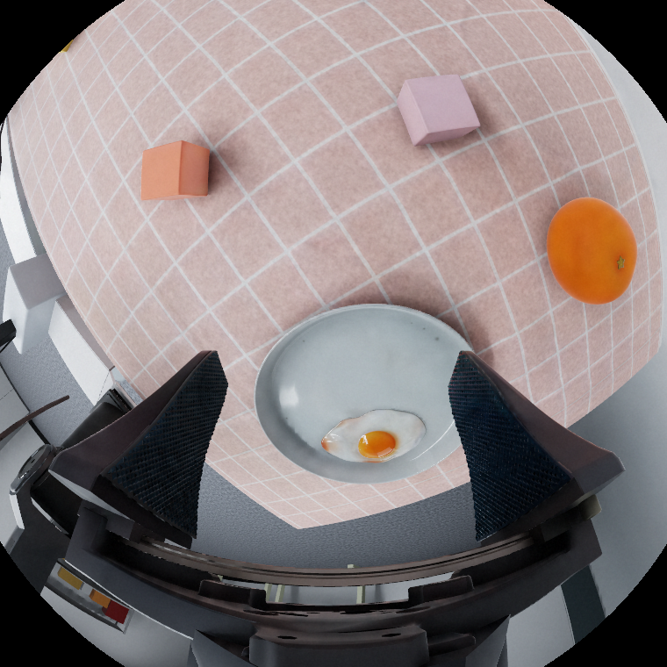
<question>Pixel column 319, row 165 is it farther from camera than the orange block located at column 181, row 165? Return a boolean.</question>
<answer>true</answer>
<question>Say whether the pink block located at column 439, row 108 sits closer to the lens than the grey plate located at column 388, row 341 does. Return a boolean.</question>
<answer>true</answer>
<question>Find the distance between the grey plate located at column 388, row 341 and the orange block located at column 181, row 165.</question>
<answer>about 7.0 inches</answer>
